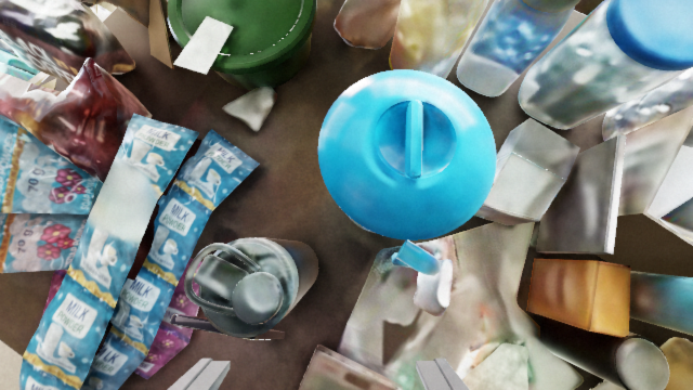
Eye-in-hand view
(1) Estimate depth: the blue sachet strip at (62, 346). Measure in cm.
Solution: 29.6 centimeters
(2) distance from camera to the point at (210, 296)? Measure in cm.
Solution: 19.2 centimeters
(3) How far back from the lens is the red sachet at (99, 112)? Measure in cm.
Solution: 30.5 centimeters
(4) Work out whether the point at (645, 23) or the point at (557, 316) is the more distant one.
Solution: the point at (557, 316)
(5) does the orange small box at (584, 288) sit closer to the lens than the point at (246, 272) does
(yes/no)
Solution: no
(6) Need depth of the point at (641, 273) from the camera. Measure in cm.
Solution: 28.1 centimeters
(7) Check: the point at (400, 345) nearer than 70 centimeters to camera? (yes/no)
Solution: yes
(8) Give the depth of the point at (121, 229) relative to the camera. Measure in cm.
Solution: 29.7 centimeters
